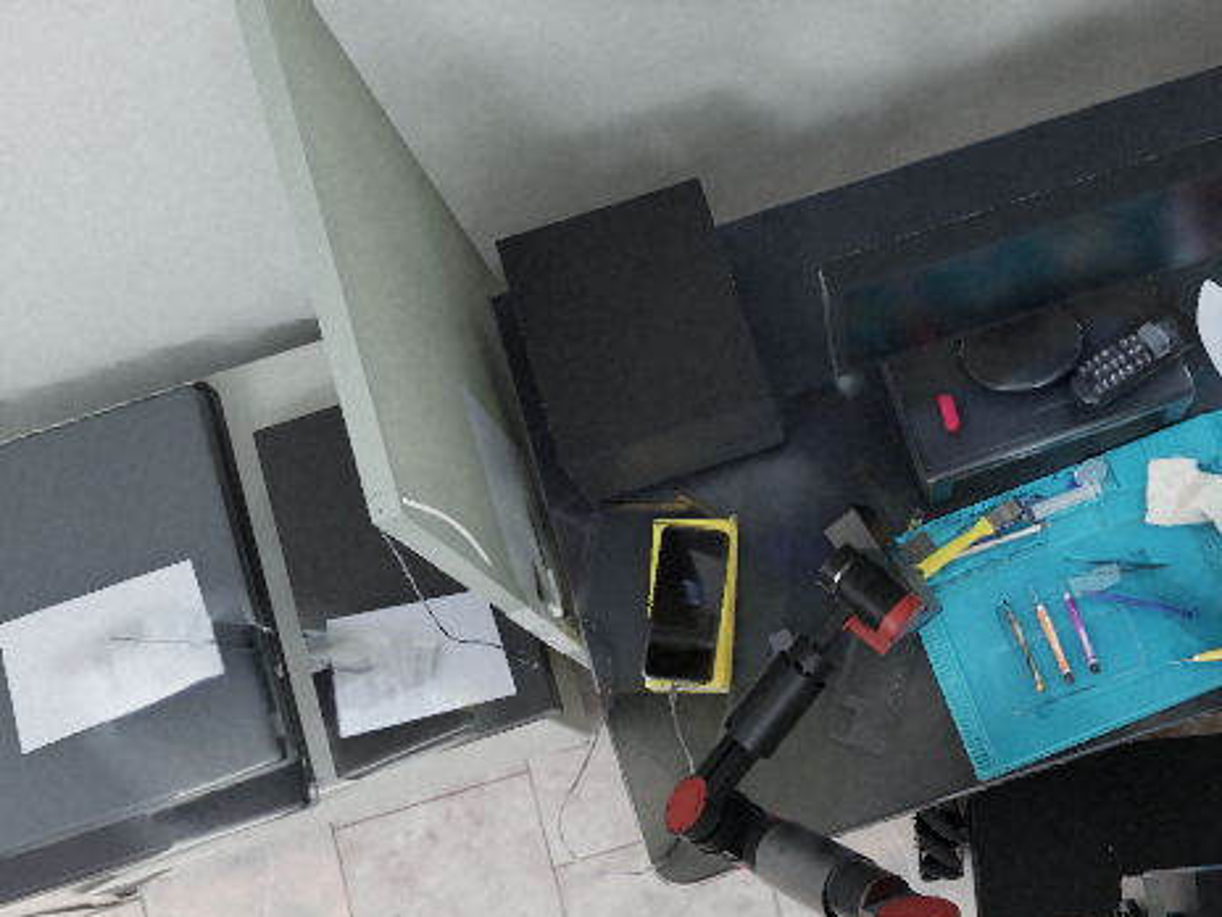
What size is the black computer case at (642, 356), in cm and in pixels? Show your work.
Physical span ≈ 33.1 cm
Opposite edges: (595, 208), (680, 476)
Apparent span = √((680 - 595)² + (476 - 208)²) = 281 px
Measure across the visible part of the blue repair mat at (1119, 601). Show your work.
Physical span ≈ 26.0 cm
Opposite edges: (1079, 503), (1162, 708)
Apparent span = √((1162 - 1079)² + (708 - 503)²) = 221 px
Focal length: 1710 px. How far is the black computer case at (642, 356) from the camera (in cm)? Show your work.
Depth = focal length × physical span / apparent span = 1710 × 33.1 / 281 = 201.4 cm
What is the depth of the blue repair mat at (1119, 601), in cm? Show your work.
Depth = focal length × physical span / apparent span = 1710 × 26.0 / 221 = 201.2 cm
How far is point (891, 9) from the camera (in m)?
2.136
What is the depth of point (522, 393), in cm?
211.0
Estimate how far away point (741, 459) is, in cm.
208.2
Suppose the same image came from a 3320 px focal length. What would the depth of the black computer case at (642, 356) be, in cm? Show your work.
Depth = focal length × physical span / apparent span = 3320 × 33.1 / 281 = 391.1 cm
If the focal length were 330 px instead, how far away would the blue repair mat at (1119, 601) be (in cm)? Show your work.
Depth = focal length × physical span / apparent span = 330 × 26.0 / 221 = 38.8 cm
